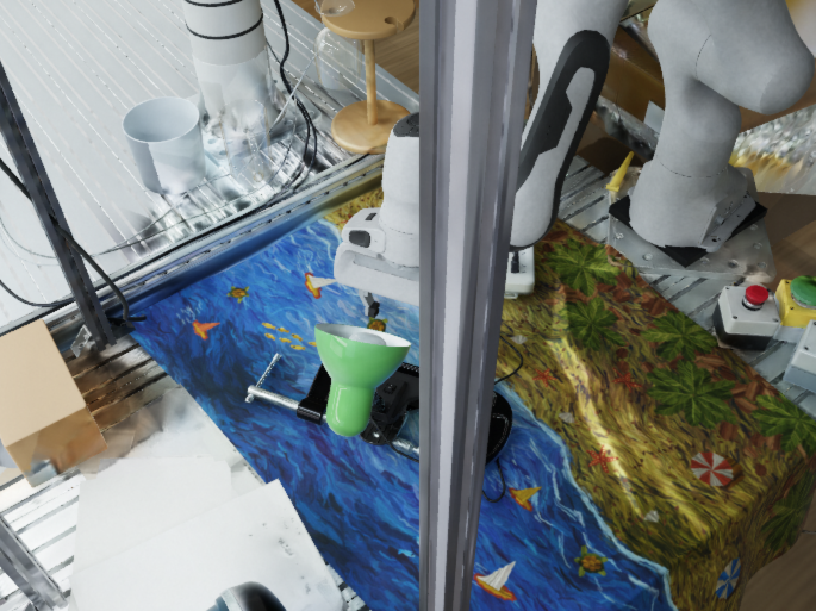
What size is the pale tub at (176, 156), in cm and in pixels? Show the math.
True span ≈ 17.0 cm
Edge pixels: (153, 99), (184, 191)
Span in the image = √((184 - 153)² + (191 - 99)²) = 97 px
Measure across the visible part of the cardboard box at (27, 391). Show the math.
True span ≈ 21.7 cm
Edge pixels: (1, 337), (67, 470)
Span in the image = √((67 - 1)² + (470 - 337)²) = 148 px
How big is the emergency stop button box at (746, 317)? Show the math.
True span ≈ 10.1 cm
Edge pixels: (712, 317), (779, 317)
Span in the image = 779 - 712 = 67 px
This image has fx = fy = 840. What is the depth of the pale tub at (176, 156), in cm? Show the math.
Depth = focal length · true span / span in the image = 840 · 17.0 / 97 = 147.2 cm
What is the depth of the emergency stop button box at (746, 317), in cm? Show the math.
Depth = focal length · true span / span in the image = 840 · 10.1 / 67 = 126.6 cm
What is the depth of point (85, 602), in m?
1.048
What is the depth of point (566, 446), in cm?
117.7
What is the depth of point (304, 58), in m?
1.742
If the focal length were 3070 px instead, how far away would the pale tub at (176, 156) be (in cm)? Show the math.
Depth = focal length · true span / span in the image = 3070 · 17.0 / 97 = 538.0 cm
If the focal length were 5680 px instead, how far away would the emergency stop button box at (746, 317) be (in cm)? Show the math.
Depth = focal length · true span / span in the image = 5680 · 10.1 / 67 = 856.2 cm
